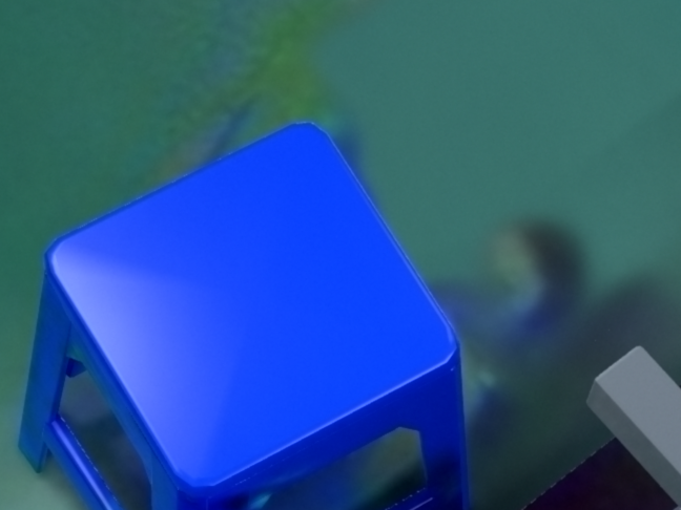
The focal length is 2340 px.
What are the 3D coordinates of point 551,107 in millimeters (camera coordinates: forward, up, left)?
(2764, 174, -248)

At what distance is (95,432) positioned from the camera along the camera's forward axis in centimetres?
256.6

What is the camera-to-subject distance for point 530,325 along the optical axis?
2.643 metres

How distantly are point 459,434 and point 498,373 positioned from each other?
0.328 m

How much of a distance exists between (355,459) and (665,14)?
68.7cm

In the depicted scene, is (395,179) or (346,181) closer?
(346,181)

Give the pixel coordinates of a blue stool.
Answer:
(226,293)

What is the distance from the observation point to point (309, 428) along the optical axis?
6.844 ft

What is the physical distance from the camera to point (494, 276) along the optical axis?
2667 mm

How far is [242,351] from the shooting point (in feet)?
6.912

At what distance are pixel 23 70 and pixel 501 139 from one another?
565mm

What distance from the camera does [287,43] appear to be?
278.5 centimetres

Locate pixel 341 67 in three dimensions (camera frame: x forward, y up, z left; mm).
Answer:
(2774, 221, -1)

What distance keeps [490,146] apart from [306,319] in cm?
67.4

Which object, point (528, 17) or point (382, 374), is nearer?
point (382, 374)

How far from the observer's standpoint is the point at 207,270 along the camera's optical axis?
2.134 meters

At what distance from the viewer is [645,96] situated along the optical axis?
109.29 inches

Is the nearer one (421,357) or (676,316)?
(421,357)
